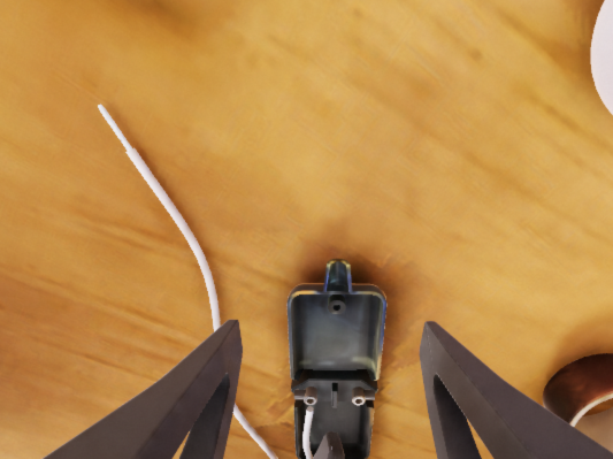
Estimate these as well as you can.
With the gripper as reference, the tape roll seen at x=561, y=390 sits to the right.
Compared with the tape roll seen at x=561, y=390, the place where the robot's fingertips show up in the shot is higher.
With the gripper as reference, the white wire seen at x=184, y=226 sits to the left.
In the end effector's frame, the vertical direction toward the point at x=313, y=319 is down.
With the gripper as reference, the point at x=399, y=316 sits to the right.
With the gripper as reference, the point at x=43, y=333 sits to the left.
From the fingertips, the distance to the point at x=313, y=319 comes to 2.6 centimetres.
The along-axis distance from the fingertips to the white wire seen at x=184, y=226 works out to 2.5 centimetres.
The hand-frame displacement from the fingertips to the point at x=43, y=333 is 11.4 centimetres left, 2.2 centimetres down and 2.5 centimetres forward.
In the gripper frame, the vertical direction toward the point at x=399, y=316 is down.
